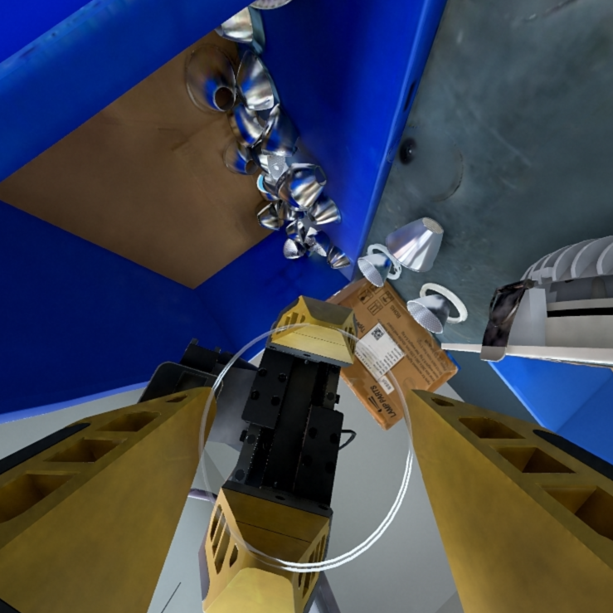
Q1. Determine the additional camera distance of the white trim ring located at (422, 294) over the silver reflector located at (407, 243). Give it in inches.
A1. 5.6 in.

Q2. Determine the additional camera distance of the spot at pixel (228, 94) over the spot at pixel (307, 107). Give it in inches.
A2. 2.8 in.

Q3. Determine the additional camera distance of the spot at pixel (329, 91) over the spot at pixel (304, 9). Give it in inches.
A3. 1.7 in.

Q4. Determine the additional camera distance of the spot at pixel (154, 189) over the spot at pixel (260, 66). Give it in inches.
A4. 4.1 in.

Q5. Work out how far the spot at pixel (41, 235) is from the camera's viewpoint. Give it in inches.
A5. 13.2 in.

